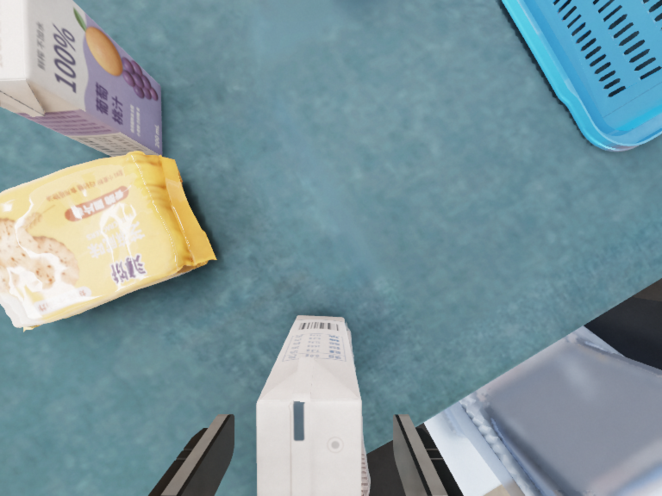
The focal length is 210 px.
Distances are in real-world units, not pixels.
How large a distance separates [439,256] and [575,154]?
0.15m

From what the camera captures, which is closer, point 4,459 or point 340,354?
point 340,354

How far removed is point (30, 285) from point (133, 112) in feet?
0.45

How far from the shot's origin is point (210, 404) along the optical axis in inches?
7.33

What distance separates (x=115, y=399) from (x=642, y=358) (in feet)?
2.33

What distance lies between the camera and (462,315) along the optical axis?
0.19 metres

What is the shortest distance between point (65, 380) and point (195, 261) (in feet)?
0.56

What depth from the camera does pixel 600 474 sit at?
21.0cm

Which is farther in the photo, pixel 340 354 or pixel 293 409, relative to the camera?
pixel 340 354

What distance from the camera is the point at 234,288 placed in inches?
7.40

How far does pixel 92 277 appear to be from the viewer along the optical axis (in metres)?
0.14

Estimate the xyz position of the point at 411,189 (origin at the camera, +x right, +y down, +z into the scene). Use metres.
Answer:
(0.072, -0.053, 0.191)

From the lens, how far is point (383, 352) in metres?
0.19

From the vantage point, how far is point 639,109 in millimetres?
170

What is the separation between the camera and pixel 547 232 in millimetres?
191

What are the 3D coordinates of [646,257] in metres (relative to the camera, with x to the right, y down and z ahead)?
(0.284, 0.008, 0.191)

